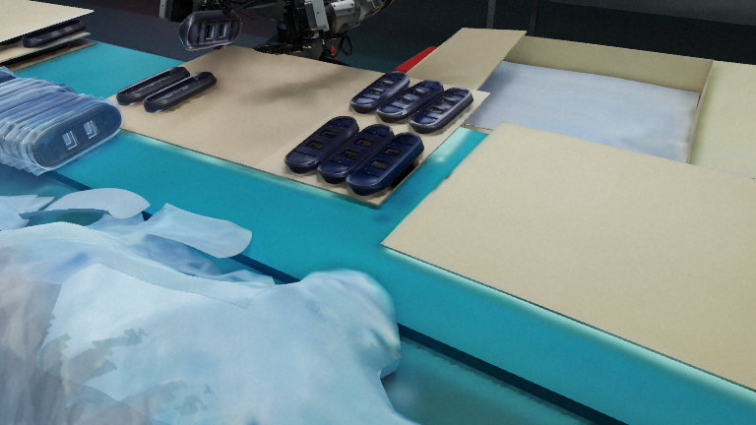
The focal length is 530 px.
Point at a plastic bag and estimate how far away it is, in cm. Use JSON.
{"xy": [184, 229], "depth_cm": 60.0}
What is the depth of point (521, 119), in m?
1.13
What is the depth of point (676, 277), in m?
0.55
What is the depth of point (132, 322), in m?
0.40
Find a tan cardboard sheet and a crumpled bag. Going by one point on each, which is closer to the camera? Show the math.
Tan cardboard sheet: at (574, 198), depth: about 66.9 cm
Crumpled bag: at (346, 302), depth: about 50.7 cm
Depths: 50.7 < 66.9
Closer to the camera: crumpled bag
